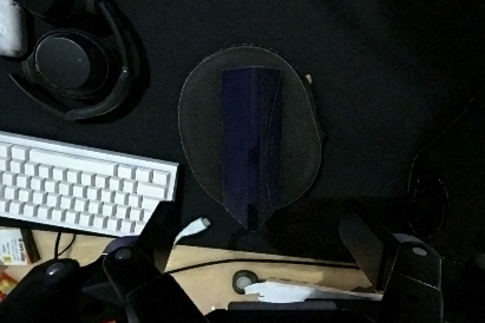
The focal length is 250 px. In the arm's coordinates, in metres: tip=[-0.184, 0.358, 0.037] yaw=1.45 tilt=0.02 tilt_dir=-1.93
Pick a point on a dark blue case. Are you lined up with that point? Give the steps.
Dark blue case: pixel (242, 182)
Going straight down, the gripper lands at: (249, 154)
Offset right in the image ~ -0.006 m
Offset up in the image ~ -0.033 m
Image right, in the arm's axes = (cos(yaw), sin(yaw)) = (cos(1.45), sin(1.45)) = (0.121, 0.993)
Image up, in the arm's axes = (-sin(yaw), cos(yaw)) = (-0.993, 0.121)
Move = offset right * image right + offset up * image up = -0.006 * (0.121, 0.993) + (-0.033) * (-0.993, 0.121) = (0.032, -0.010) m
Target = tip + move = (-0.184, 0.358) + (0.032, -0.010) = (-0.152, 0.348) m
Length of the move = sqrt(0.032**2 + (-0.010)**2) = 0.034 m
Lined up (within 0.02 m)? 0.034 >= 0.02, so no
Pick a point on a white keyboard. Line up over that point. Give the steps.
White keyboard: pixel (51, 169)
Going straight down, the gripper lands at: (249, 154)
Offset right in the image ~ -0.266 m
Offset up in the image ~ -0.049 m
Image right, in the arm's axes = (cos(yaw), sin(yaw)) = (cos(1.45), sin(1.45)) = (0.121, 0.993)
Image up, in the arm's axes = (-sin(yaw), cos(yaw)) = (-0.993, 0.121)
Move = offset right * image right + offset up * image up = -0.266 * (0.121, 0.993) + (-0.049) * (-0.993, 0.121) = (0.016, -0.270) m
Target = tip + move = (-0.184, 0.358) + (0.016, -0.270) = (-0.168, 0.088) m
Length of the move = sqrt(0.016**2 + (-0.270)**2) = 0.270 m
Lined up before the move (within 0.02 m)? 0.270 >= 0.02, so no
